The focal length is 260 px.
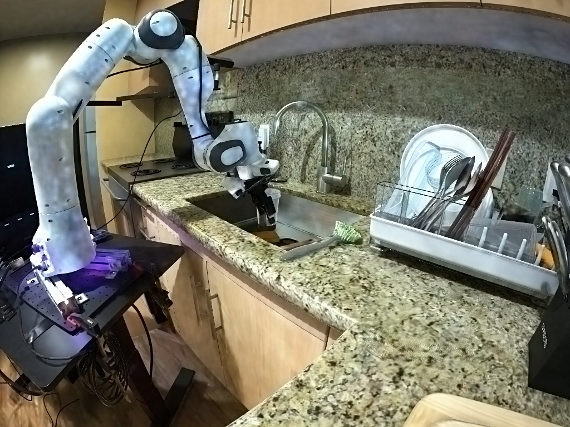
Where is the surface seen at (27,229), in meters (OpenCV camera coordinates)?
(-0.966, 0.062, 0.620)

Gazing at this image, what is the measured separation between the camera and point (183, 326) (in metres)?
1.051

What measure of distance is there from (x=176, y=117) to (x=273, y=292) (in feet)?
6.447

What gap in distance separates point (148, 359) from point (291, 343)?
1.046m

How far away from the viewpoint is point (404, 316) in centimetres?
33.3

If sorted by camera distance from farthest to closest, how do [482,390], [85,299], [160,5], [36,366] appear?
[160,5]
[85,299]
[36,366]
[482,390]

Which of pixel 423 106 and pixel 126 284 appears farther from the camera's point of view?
pixel 423 106

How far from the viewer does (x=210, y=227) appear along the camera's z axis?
62.6cm

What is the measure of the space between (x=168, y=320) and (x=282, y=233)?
21.09 inches

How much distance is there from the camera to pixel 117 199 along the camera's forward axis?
1.058m

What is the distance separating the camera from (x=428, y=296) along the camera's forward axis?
0.375m

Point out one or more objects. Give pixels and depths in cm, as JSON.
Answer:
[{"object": "dish rack", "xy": [390, 203], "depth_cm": 44.7}, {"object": "sink faucet spout", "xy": [308, 104], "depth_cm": 89.3}, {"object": "scrubber", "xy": [350, 237], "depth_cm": 56.7}]

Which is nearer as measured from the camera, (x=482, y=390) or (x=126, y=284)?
(x=482, y=390)

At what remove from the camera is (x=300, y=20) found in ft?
2.009

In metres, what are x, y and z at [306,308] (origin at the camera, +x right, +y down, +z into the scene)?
(0.035, 0.150, 0.387)

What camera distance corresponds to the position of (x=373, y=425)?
0.582 feet

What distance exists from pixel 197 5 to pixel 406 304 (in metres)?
1.464

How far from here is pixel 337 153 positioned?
3.221 feet
